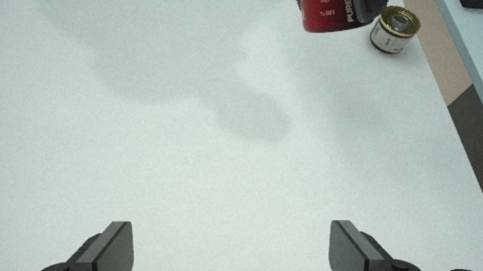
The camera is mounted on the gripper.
- After a 20 cm push forward along its pointing axis, is the end effector still shy of the food can located at (387, 35)? Write 1 for yes and 0 for no.
- 1
- After a 40 cm push forward along its pointing axis, is the end effector still shy of the spot at (459, 219)? Write 1 for yes and 0 for no.
- 0
- After a 8 cm push forward along its pointing axis, is the end effector still shy of the spot at (317, 246)? Write 1 for yes and 0 for no.
- 1
